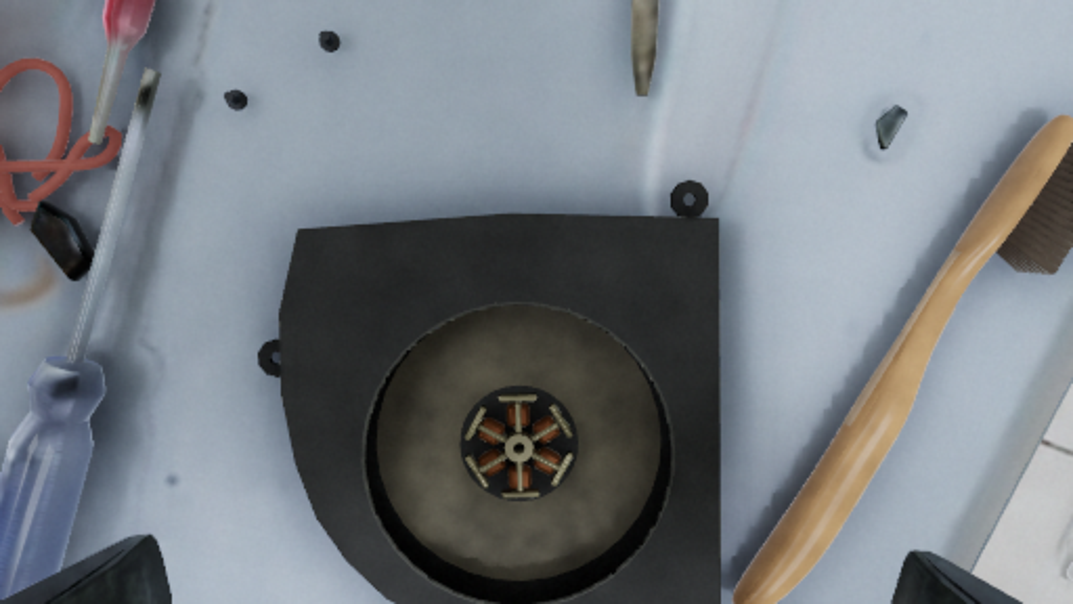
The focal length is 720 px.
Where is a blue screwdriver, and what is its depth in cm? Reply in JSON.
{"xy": [36, 514], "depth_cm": 13.9}
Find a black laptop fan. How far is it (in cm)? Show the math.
Location: (422, 355)
Edge pixels: (280, 392), (720, 392)
Size in pixels = 720 − 280 = 440 px
Real size ≈ 8.6 cm
Depth = focal length × real size / size in pixels = 720 × 8.6 / 440 = 14.1 cm
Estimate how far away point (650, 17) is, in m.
0.140
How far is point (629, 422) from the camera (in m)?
0.152
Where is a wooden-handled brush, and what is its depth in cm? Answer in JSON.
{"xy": [1023, 223], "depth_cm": 14.1}
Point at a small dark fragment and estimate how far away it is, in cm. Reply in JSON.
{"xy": [883, 133], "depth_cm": 14.7}
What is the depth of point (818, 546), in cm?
14.6
